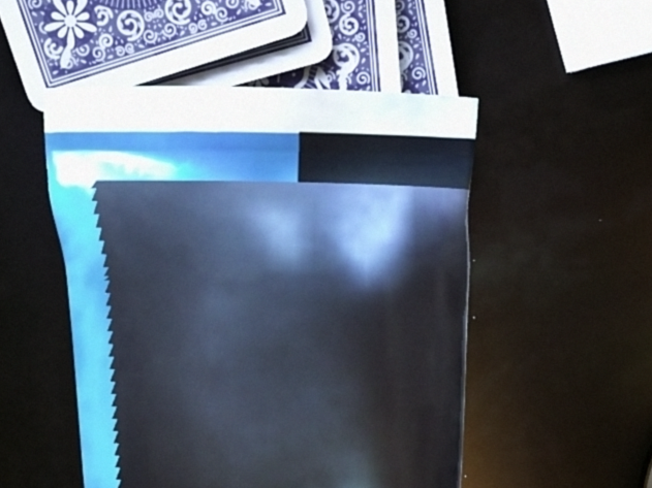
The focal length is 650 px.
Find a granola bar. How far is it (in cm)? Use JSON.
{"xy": [183, 228], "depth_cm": 7.5}
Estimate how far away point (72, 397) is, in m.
0.160
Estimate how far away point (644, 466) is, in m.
0.162
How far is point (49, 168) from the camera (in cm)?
7.7
